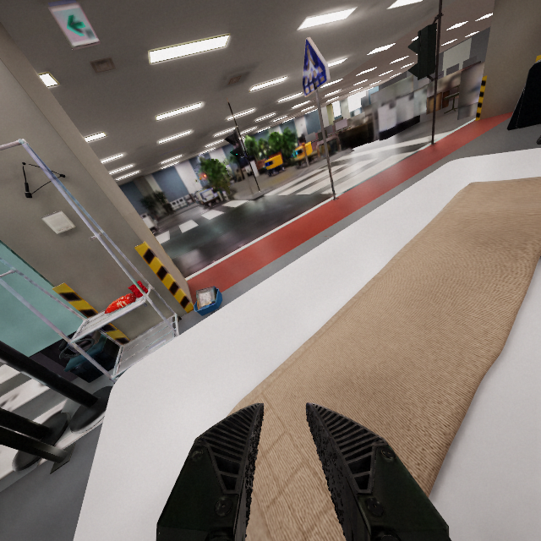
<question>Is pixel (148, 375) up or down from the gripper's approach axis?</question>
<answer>The gripper should go down.</answer>
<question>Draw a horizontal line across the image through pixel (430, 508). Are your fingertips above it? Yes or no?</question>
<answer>Yes.</answer>
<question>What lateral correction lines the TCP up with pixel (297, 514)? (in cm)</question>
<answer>Probably 1.2cm to the right.</answer>
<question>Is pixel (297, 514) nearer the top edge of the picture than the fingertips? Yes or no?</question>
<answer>No.</answer>
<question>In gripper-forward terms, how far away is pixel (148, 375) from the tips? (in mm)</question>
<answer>It's 212mm.</answer>
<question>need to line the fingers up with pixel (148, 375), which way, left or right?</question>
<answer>Should be left.</answer>
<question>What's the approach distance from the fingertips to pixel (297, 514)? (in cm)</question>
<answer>Estimated 2.6cm.</answer>
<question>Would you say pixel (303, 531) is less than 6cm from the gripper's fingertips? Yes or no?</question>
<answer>No</answer>
